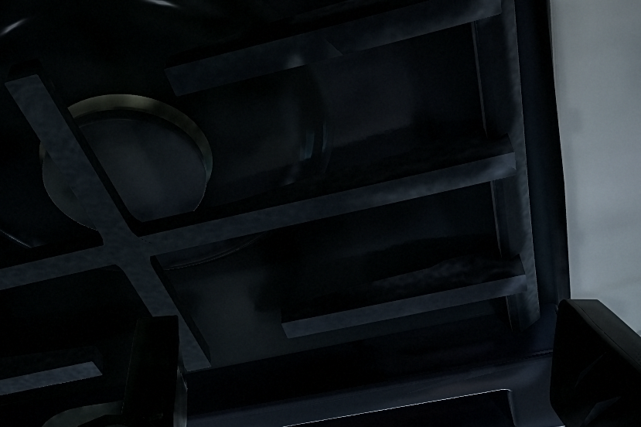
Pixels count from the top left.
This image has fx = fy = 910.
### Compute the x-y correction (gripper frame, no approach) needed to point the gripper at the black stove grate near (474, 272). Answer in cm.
right 7.1 / down 4.3

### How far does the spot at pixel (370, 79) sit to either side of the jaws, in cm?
right 3.3

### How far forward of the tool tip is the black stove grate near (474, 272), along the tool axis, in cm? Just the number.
14.8

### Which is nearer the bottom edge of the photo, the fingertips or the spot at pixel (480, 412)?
the spot at pixel (480, 412)

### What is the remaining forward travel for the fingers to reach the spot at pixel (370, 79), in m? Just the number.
0.163

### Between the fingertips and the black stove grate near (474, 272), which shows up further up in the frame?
the black stove grate near (474, 272)

